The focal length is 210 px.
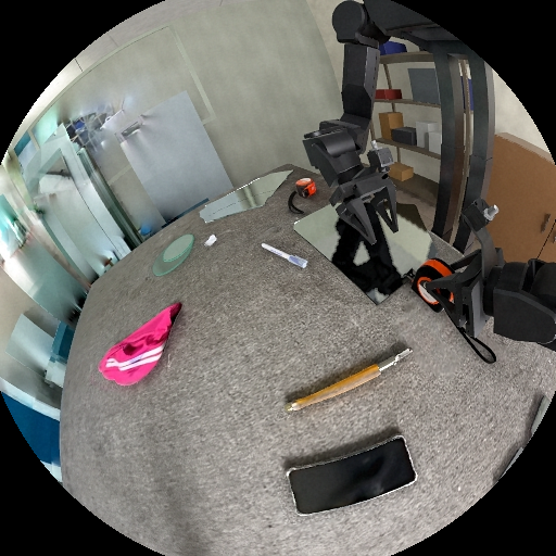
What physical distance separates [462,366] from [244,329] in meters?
0.35

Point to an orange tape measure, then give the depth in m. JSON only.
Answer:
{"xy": [305, 191], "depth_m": 0.553}

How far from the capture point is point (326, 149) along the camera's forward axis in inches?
11.20

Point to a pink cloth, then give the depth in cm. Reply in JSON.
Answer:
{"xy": [142, 348], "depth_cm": 36.1}

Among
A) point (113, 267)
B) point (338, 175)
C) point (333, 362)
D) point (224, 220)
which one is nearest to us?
point (333, 362)

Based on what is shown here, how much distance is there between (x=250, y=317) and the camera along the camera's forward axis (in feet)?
1.18

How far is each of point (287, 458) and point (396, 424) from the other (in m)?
0.14

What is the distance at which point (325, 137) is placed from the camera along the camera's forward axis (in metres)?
0.28

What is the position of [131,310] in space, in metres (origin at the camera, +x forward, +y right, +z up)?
(0.504, -0.435, -0.095)

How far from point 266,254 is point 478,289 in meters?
0.40

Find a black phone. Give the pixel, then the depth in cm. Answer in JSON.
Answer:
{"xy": [344, 478], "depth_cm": 14.6}

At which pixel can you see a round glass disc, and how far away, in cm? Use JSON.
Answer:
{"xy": [187, 242], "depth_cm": 62.2}

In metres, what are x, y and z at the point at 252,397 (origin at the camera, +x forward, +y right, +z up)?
(0.261, -0.037, -0.172)

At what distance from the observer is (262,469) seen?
185mm

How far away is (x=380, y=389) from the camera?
0.21 m

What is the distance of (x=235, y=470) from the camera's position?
0.19m

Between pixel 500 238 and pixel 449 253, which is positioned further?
pixel 500 238

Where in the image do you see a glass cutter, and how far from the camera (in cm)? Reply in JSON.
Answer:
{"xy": [371, 370], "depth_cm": 22.3}

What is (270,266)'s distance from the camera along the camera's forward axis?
431mm

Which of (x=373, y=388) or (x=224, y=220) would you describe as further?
(x=224, y=220)

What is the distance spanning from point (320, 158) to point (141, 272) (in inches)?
26.87

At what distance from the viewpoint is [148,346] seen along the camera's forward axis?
1.172 feet
